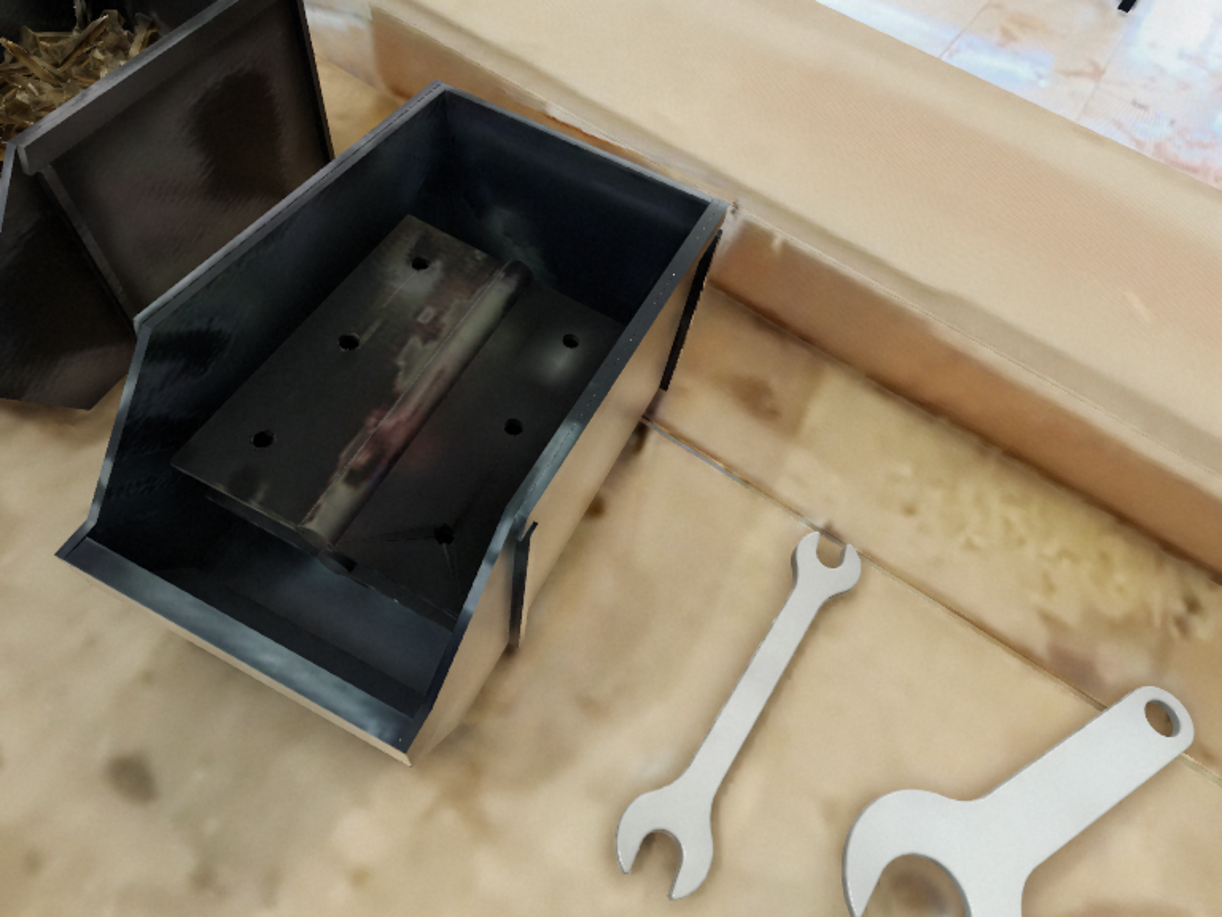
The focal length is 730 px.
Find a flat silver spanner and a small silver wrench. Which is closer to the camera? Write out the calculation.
Flat silver spanner: at (987, 877), depth ≈ 17.6 cm
Small silver wrench: at (774, 653), depth ≈ 19.7 cm
Depths: 17.6 < 19.7
Closer: flat silver spanner
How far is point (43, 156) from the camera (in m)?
0.170
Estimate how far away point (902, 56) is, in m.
0.299
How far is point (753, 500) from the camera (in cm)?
22.9
